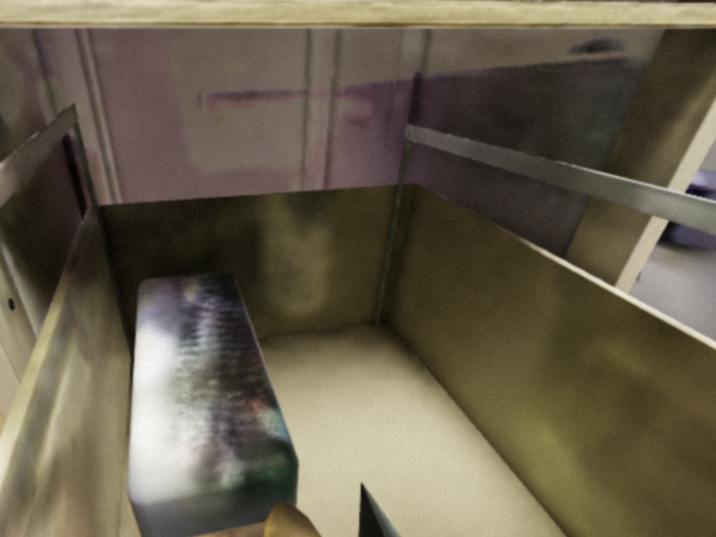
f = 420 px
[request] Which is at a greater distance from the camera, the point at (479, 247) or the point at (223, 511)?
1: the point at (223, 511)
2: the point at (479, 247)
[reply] 2
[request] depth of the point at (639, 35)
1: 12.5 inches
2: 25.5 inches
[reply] 1
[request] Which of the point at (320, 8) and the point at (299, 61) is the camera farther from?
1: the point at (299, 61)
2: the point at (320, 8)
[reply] 1
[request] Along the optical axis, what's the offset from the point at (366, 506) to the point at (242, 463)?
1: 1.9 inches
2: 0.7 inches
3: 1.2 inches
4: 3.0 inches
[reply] 3
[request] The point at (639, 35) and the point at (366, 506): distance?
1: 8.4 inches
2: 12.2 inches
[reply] 2
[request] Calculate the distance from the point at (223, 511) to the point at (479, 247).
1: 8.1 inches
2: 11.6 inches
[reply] 2
